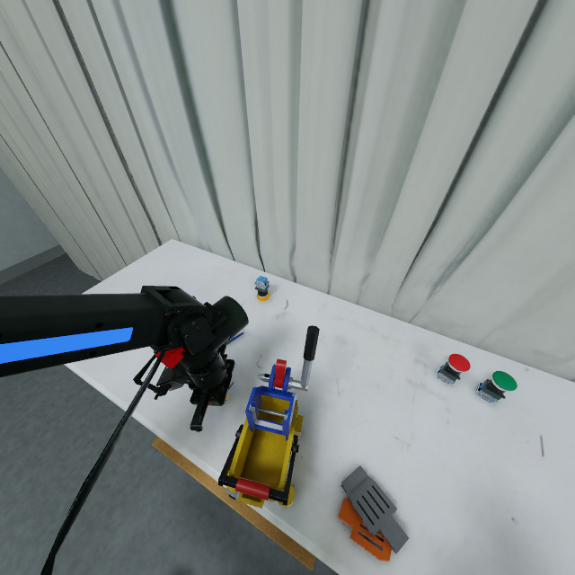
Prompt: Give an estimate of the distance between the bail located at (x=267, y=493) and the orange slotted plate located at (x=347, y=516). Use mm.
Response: 173

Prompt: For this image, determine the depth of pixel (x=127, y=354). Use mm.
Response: 605

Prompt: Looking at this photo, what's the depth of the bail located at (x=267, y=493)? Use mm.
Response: 309

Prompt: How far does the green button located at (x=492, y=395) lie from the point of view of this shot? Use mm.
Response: 507

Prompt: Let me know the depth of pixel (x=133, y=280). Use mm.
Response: 807

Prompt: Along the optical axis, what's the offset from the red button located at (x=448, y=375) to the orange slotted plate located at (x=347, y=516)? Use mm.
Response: -153

